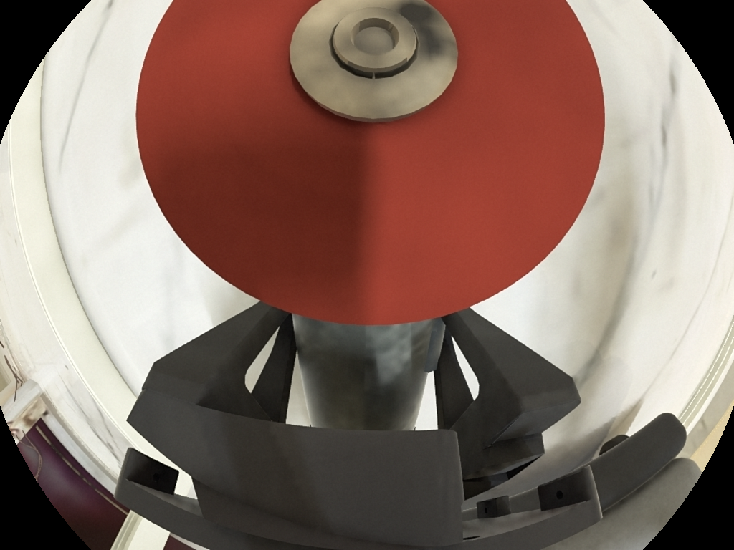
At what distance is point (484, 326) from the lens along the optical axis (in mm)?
74

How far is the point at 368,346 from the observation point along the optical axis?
3.27 inches

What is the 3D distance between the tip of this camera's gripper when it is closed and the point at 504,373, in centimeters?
7.7

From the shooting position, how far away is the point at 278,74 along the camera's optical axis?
0.04 m

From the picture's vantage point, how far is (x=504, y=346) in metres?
0.06

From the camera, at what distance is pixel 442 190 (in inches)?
1.61

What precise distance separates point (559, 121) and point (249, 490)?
0.286ft

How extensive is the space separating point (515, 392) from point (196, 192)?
74 millimetres

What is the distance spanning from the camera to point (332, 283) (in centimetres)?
4.7

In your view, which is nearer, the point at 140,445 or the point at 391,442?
the point at 391,442

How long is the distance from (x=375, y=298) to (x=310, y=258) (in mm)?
14

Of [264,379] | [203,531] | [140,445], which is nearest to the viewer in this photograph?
[203,531]

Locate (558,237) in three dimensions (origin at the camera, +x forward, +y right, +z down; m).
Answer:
(0.043, 0.038, -0.007)

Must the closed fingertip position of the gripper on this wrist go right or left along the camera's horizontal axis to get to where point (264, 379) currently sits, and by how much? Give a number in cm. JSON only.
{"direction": "left", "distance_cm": 4.1}

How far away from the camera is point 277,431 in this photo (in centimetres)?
4.0

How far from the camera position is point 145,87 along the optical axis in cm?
3.2

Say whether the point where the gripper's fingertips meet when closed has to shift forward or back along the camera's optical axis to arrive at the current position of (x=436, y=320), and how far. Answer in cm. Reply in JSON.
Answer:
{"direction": "back", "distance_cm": 2.4}

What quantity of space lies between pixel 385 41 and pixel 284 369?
10.6cm

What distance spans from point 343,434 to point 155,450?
34.0cm

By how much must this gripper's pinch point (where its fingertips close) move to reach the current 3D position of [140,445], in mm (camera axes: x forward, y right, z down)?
(59, -254, 185)

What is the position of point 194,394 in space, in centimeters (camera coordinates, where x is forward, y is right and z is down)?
(4.3, -3.5, 2.4)

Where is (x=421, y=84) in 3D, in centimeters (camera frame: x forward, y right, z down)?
(3.3, 0.8, -2.9)

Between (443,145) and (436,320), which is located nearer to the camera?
(443,145)

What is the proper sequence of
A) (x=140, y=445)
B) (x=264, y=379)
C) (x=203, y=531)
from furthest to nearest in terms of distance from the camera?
1. (x=140, y=445)
2. (x=264, y=379)
3. (x=203, y=531)

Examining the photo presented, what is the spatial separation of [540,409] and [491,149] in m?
0.05

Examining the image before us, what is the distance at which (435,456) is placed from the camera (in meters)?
0.04
